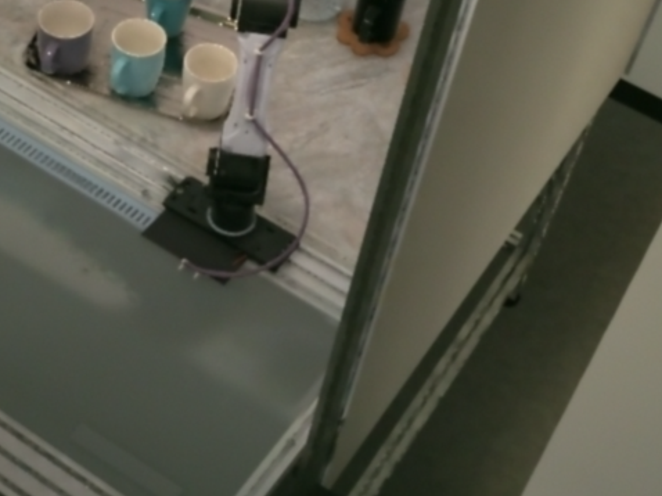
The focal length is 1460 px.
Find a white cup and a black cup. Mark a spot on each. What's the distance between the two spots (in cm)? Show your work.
White cup: pixel (209, 75), depth ≈ 227.3 cm
Black cup: pixel (371, 10), depth ≈ 235.6 cm
Offset across the image ≈ 28.1 cm
Depth offset = 235.6 - 227.3 = 8.3 cm
Total distance = sqrt(offset across the image^2 + depth offset^2) = sqrt(28.1^2 + 8.3^2) = 29.3 cm
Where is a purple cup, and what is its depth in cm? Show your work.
Location: (72, 24)
Opposite edges: (65, 0), (65, 73)
Apparent size = 73 - 0 = 73 px
Actual size ≈ 11.5 cm
Depth = focal length * actual size / apparent size = 1460 * 11.5 / 73 = 230.0 cm
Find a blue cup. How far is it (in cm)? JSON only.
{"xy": [173, 10], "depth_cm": 231.9}
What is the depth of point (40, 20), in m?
2.267
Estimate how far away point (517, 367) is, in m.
2.964
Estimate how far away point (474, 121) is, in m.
1.544
